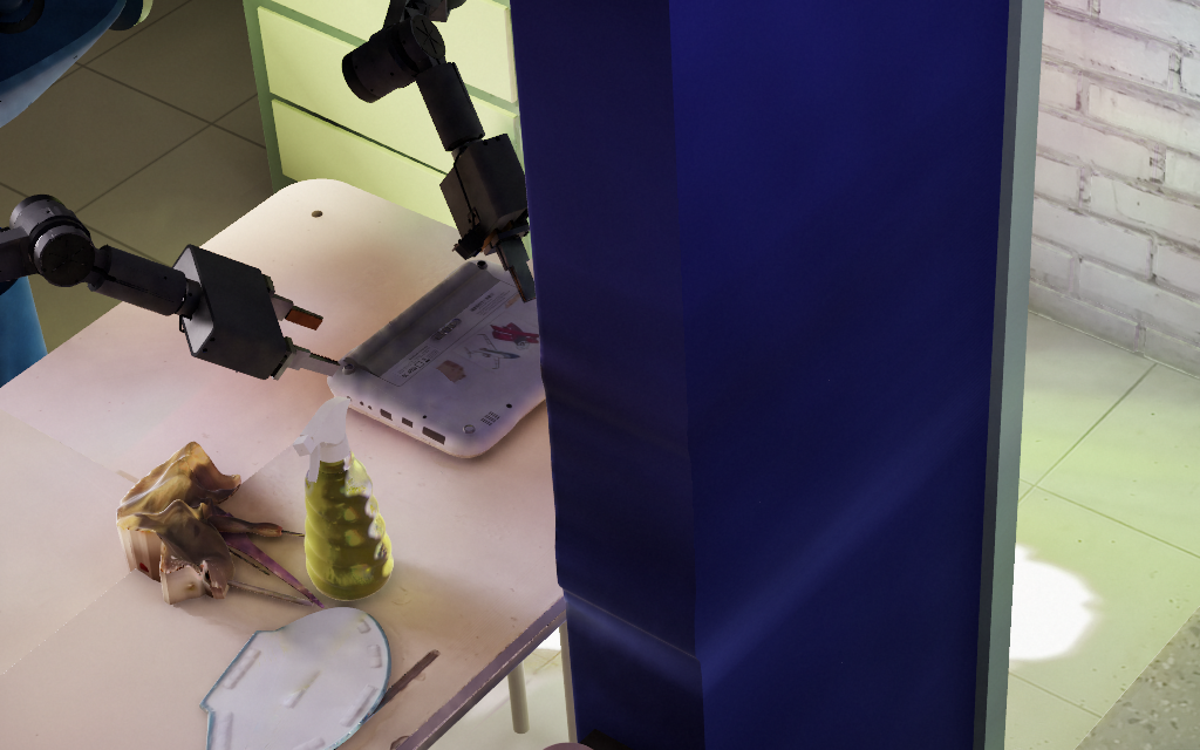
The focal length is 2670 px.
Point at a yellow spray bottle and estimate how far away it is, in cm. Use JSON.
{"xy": [356, 560], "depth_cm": 253.9}
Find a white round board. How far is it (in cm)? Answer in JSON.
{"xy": [322, 707], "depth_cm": 245.8}
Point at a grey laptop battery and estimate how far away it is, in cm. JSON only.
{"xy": [366, 358], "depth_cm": 280.6}
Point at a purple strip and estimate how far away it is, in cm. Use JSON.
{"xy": [243, 545], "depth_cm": 264.2}
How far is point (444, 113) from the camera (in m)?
2.819
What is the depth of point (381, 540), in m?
2.558
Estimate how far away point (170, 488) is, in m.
2.658
